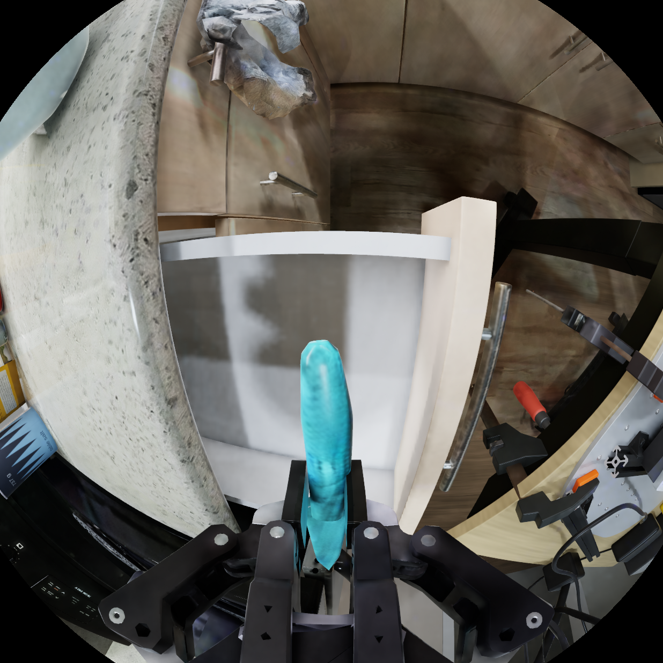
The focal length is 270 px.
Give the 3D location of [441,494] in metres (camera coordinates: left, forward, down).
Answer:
(-0.630, 1.270, 0.934)

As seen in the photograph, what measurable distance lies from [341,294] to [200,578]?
20.9 cm

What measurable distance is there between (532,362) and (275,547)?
122.3 centimetres

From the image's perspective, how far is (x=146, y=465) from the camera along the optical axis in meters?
0.163

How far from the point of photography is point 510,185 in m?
0.718

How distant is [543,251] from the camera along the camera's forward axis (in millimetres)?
500

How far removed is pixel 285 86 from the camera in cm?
23.3

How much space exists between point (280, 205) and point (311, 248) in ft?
1.000

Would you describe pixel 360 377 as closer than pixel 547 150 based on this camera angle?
Yes

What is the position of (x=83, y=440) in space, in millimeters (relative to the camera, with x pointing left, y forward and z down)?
(267, 188, 116)

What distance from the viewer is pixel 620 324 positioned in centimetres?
69.2

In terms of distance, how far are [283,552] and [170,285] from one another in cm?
27.0

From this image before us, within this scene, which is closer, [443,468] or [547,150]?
[443,468]

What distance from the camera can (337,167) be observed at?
2.662ft

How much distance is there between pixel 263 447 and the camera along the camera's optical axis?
30.8 cm

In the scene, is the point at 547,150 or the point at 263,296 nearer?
the point at 263,296

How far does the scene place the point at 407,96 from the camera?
669 mm
